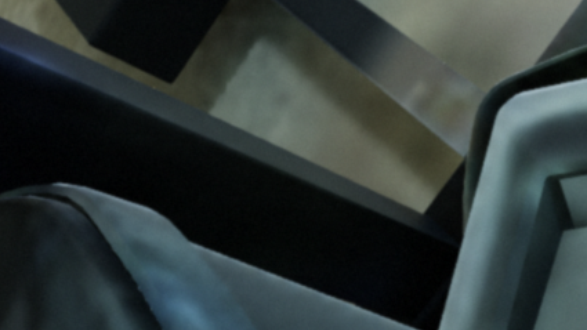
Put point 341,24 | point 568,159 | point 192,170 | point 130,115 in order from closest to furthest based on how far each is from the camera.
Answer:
1. point 568,159
2. point 130,115
3. point 192,170
4. point 341,24

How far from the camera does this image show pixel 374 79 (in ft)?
2.871

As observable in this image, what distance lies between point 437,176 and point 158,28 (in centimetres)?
40.4

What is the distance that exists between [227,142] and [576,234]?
0.443 metres

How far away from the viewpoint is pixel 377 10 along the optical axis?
1037 millimetres

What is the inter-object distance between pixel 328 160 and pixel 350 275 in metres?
0.359

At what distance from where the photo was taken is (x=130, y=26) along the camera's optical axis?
41.19 inches

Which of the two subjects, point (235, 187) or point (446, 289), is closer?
point (235, 187)

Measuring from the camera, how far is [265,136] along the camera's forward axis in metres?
1.109

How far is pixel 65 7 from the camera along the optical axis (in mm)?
1103

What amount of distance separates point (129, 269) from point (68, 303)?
24mm

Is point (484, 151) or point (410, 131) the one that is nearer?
point (484, 151)

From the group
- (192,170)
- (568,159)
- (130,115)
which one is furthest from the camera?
(192,170)

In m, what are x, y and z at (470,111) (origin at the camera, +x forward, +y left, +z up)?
(0.777, -0.165, 0.050)

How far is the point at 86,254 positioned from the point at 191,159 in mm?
226

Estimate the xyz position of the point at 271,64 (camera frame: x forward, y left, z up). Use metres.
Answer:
(1.146, 0.029, 0.136)

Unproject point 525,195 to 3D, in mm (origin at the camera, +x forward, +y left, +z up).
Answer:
(114, -32, -4)

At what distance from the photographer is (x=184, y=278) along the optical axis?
0.995 ft

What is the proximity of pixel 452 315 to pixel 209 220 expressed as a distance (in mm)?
450

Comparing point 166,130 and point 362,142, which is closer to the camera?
point 166,130

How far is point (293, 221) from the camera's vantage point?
60.5cm

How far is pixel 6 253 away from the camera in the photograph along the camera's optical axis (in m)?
0.343

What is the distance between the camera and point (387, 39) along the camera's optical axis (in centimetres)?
88.1
